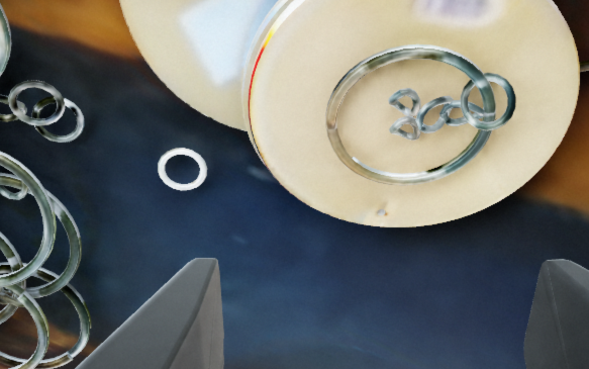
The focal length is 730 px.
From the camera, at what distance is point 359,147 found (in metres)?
0.118

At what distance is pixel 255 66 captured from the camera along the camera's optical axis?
0.108 meters

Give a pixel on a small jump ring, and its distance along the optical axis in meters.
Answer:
[202,166], 0.126 meters

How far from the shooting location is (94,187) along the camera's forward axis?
0.429 ft

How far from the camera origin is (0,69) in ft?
0.375

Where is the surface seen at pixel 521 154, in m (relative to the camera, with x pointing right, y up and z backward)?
(0.037, 0.005, -0.119)

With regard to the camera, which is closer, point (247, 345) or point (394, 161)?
point (394, 161)

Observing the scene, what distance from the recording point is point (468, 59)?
0.348 feet

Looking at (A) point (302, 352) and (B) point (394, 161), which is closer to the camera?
(B) point (394, 161)

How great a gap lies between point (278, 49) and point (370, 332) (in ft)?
0.228

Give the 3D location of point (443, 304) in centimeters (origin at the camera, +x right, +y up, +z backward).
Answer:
(3.0, -2.4, -14.7)

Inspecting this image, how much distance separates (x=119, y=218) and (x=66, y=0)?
0.135ft

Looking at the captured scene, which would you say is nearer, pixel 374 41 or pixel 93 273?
pixel 374 41

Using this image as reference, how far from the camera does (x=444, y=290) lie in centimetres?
14.5

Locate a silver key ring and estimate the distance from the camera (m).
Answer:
[419, 51], 0.104 m

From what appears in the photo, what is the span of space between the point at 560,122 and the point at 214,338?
6.8 cm

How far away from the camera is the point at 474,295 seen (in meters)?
0.146

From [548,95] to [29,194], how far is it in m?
0.090

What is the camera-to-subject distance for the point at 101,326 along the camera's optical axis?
0.148 meters
